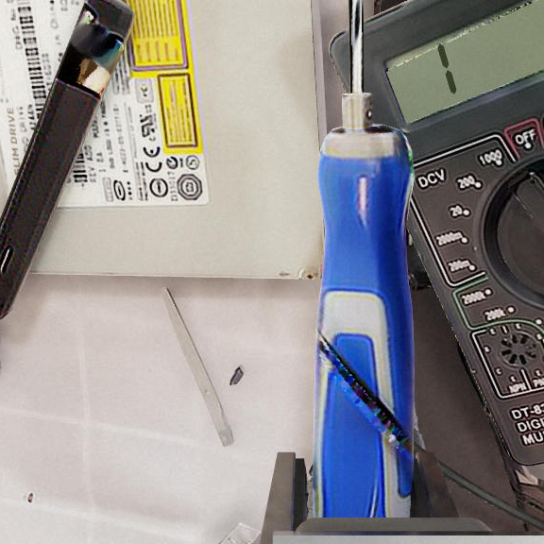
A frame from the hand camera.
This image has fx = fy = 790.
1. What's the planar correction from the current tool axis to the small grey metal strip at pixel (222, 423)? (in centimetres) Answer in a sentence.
You'd move 4.0 cm left and 2.6 cm down.
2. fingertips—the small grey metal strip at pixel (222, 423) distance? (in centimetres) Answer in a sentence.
That's about 9.8 cm.
